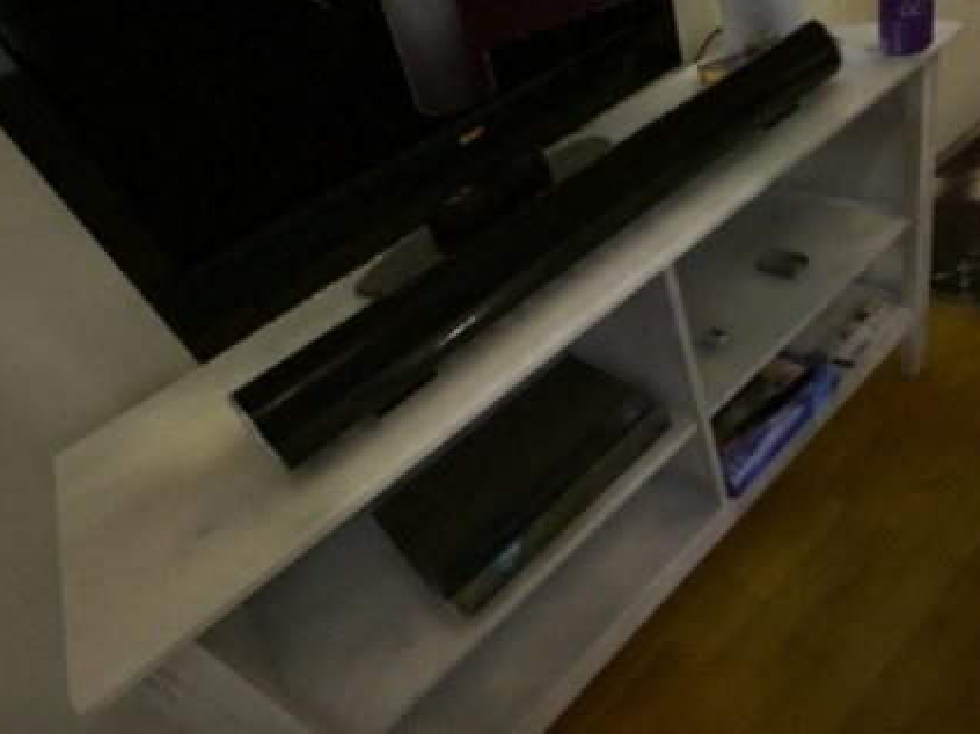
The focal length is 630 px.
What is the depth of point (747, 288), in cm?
103.3
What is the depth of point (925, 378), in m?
1.238
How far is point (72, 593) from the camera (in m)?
0.491
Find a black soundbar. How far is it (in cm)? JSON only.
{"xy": [469, 288], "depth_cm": 56.8}
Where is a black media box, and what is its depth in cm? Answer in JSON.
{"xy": [522, 468], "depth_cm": 79.3}
